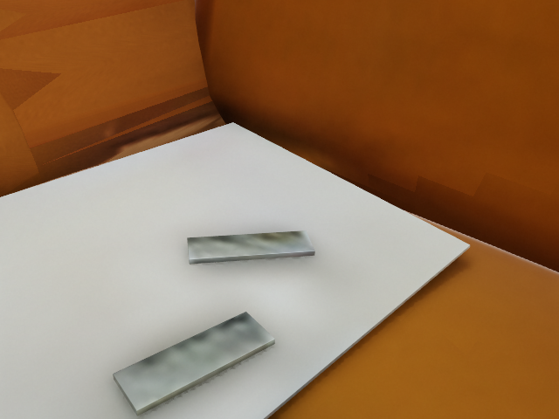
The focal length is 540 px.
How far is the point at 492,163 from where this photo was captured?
12.23 inches

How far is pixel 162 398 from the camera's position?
18.9 cm

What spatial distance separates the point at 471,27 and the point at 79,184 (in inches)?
9.71

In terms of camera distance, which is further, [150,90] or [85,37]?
[150,90]

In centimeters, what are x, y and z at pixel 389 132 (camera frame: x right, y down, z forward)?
(7.1, -5.0, 34.8)

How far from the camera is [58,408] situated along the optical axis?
0.188 meters

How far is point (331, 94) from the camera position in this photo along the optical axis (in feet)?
1.212

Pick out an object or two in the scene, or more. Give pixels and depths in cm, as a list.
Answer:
- metal strip [231, 340]: 21.4 cm

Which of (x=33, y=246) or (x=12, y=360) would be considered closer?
(x=12, y=360)

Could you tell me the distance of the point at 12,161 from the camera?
34.0cm

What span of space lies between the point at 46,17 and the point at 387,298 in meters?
0.284

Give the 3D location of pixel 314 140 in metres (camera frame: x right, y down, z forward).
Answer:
(0.026, -0.050, 0.394)

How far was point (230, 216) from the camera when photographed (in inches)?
12.00

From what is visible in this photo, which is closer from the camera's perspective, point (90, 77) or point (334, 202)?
point (334, 202)

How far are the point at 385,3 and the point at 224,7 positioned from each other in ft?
0.452

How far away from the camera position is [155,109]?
412mm

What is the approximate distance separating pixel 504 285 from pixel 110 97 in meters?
0.284

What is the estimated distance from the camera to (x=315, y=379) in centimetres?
20.7
